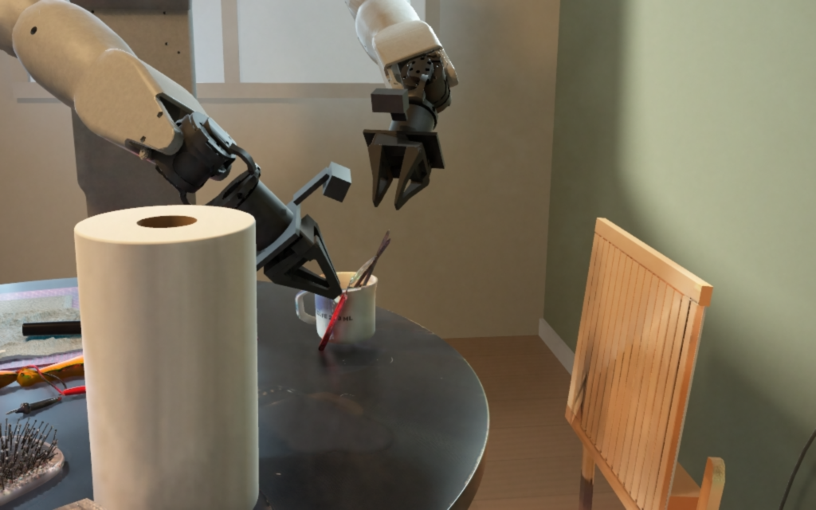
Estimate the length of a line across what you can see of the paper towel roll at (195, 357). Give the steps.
Real size ≈ 12.0 cm
Endpoints: (83, 359), (257, 356)
Size in the image = sqrt((257 - 83)^2 + (359 - 356)^2) = 174 px
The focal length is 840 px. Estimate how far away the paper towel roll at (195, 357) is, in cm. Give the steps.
Depth = focal length * real size / size in the image = 840 * 12.0 / 174 = 57.9 cm
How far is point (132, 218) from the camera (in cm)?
61.3
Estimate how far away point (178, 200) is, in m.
1.341
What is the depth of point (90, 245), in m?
0.558
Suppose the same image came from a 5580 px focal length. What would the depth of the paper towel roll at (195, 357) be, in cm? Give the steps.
Depth = focal length * real size / size in the image = 5580 * 12.0 / 174 = 384.8 cm
